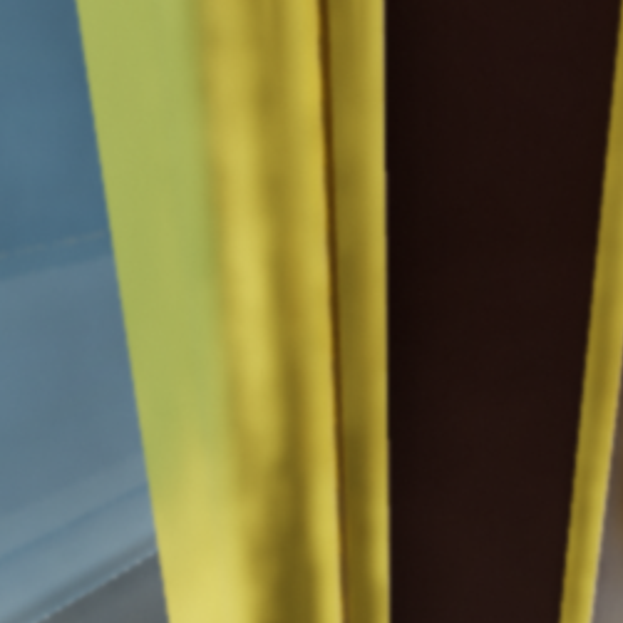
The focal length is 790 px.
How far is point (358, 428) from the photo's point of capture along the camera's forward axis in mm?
41

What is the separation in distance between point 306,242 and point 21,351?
0.107 m

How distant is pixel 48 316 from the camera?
0.133 metres

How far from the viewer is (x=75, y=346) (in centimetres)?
14.1

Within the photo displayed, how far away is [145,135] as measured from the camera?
0.123ft

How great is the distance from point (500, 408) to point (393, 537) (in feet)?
0.037

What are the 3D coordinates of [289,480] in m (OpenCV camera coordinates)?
(-0.001, 0.009, 0.039)

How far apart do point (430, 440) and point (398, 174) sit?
0.017 m

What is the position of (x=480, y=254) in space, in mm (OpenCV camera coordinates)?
(10, -3, 49)

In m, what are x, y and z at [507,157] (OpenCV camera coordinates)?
(0.012, -0.009, 0.048)

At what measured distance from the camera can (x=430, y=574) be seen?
0.176ft

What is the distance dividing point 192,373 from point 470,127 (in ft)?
0.069

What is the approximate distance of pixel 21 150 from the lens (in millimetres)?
115

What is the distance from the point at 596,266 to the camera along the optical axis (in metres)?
0.053

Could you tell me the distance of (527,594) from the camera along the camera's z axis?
2.32 inches

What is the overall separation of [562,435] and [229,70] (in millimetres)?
36

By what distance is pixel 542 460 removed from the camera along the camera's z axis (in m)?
0.056
